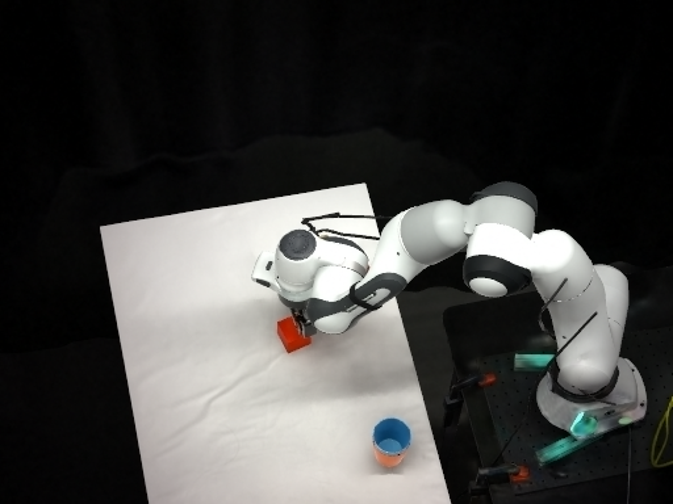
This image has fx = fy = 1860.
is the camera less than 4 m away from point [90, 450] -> no
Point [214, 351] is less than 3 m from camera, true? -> no
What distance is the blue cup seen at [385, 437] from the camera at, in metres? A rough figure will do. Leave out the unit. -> 3.8
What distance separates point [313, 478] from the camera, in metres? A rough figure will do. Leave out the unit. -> 3.8
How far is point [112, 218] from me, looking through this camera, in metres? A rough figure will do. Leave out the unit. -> 4.4
